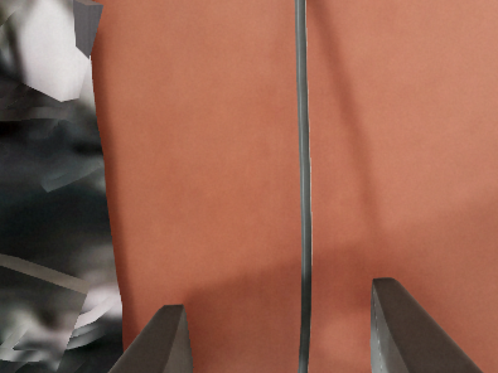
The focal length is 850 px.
<question>Please estimate how far the spot at pixel column 92, row 93 lies ahead of the gripper tips along its pointing axis.</question>
<answer>0.6cm.</answer>
<question>Give the horizontal offset in the image from the fingertips to the spot at pixel column 92, row 93.
Options: left: 2.2cm | right: 2.2cm</question>
<answer>left: 2.2cm</answer>
